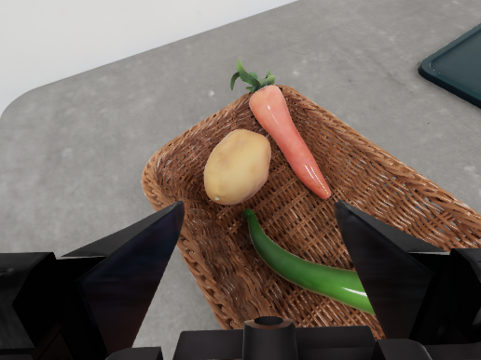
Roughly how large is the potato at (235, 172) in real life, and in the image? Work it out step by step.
Real size ≈ 7.8 cm
Edge pixels: (225, 204), (249, 131)
Apparent size = √((249 - 225)² + (204 - 131)²) = 77 px
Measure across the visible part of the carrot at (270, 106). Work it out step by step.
Real size ≈ 14.8 cm
Edge pixels: (236, 61), (320, 171)
Apparent size = √((320 - 236)² + (171 - 61)²) = 138 px
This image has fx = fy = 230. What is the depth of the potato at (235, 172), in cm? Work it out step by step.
Depth = focal length · real size / apparent size = 230 · 7.8 / 77 = 23.3 cm
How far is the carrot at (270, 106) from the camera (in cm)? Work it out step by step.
Depth = focal length · real size / apparent size = 230 · 14.8 / 138 = 24.7 cm
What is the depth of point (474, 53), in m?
0.345
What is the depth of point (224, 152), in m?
0.220
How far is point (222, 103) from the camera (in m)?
0.361
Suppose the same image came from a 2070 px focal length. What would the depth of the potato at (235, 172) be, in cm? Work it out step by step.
Depth = focal length · real size / apparent size = 2070 · 7.8 / 77 = 209.7 cm
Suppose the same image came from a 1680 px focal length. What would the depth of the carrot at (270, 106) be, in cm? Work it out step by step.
Depth = focal length · real size / apparent size = 1680 · 14.8 / 138 = 180.2 cm
